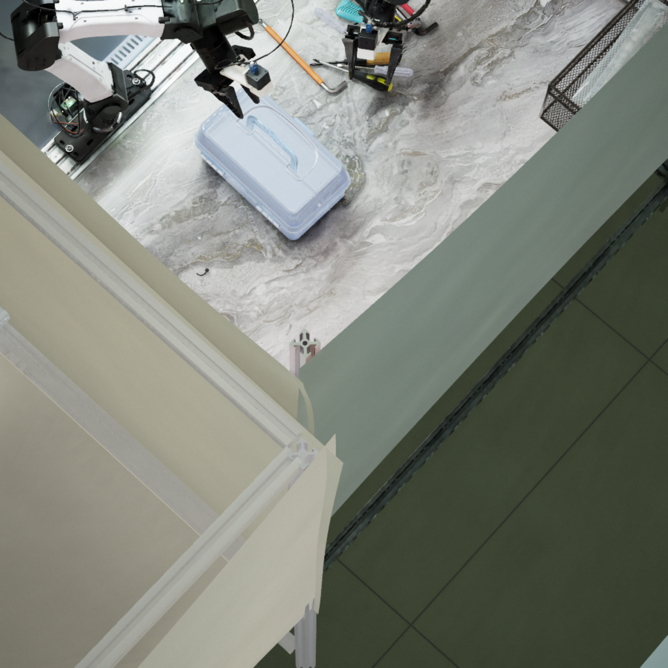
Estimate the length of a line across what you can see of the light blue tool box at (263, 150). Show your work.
True span ≈ 27.0 cm
Edge pixels: (218, 108), (328, 211)
Apparent span = √((328 - 218)² + (211 - 108)²) = 151 px
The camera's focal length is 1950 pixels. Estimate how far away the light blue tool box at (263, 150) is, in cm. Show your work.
Distance = focal length × true span / apparent span = 1950 × 27.0 / 151 = 348.7 cm
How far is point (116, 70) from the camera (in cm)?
351.0
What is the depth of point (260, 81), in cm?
333.3
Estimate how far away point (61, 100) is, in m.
3.70
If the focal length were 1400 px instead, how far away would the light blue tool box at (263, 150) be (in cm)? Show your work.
Distance = focal length × true span / apparent span = 1400 × 27.0 / 151 = 250.3 cm
